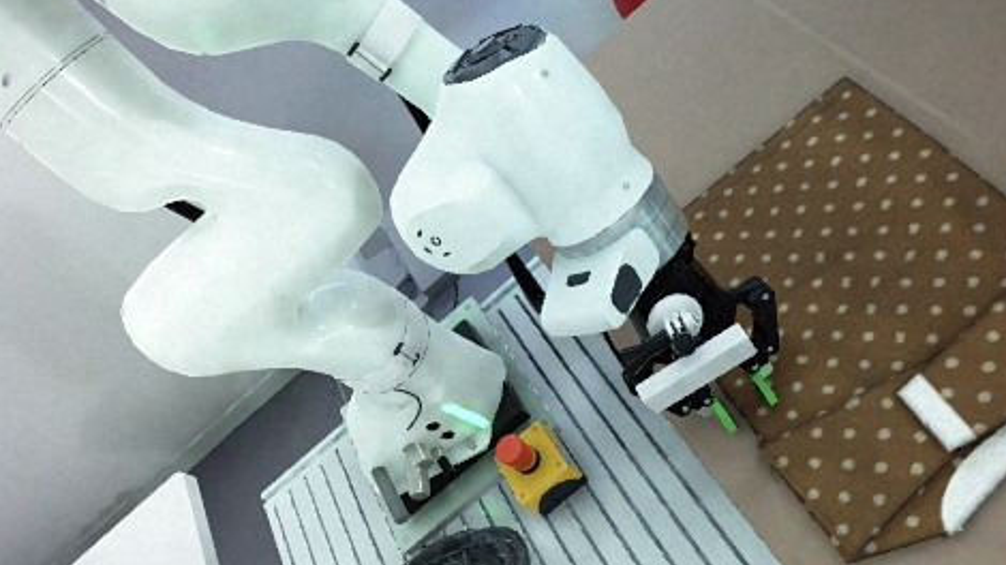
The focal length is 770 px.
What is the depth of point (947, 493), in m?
0.574
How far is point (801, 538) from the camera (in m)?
0.613
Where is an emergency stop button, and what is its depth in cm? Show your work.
Position in the image: (531, 469)
Edge pixels: (509, 486), (567, 448)
Span in pixels = sqrt((567 - 509)^2 + (486 - 448)^2) = 69 px
Physical span ≈ 7.6 cm
Depth = focal length * physical span / span in pixels = 770 * 7.6 / 69 = 84.8 cm
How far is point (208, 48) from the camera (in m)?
0.496
